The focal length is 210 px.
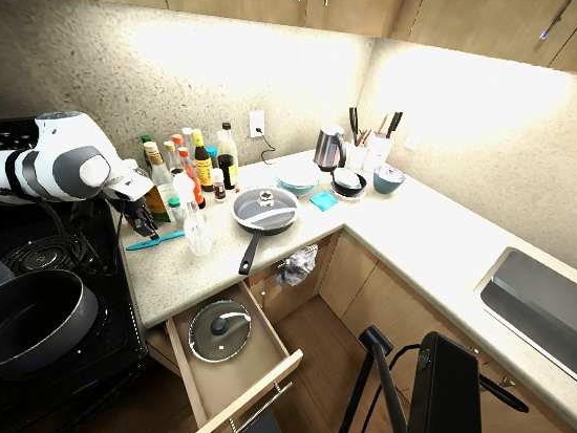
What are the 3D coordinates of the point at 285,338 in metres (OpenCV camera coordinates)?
(-0.005, 0.795, 1.314)

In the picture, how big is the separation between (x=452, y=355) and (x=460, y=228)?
3.414 ft

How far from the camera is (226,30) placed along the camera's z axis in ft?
2.647

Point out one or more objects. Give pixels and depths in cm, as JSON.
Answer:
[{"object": "utensil holder", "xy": [359, 156], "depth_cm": 120.6}, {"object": "steel kettle", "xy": [333, 141], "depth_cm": 109.7}, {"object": "drawer", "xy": [237, 375], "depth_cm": 59.5}]

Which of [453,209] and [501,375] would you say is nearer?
[501,375]

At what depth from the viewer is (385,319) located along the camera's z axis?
971mm

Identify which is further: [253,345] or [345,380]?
[345,380]

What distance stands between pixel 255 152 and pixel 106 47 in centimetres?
63.3

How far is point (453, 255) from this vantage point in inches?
31.78

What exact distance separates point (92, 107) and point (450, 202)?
5.128ft

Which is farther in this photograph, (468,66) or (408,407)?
(408,407)

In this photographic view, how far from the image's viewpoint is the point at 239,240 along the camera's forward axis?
2.568 feet

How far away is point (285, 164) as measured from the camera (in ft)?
3.489

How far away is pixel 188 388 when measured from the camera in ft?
1.648

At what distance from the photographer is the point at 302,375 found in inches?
45.94

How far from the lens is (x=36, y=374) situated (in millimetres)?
423

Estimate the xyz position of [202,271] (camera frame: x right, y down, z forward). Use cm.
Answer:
(-26.8, 18.0, 67.7)

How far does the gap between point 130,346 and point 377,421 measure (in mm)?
1285
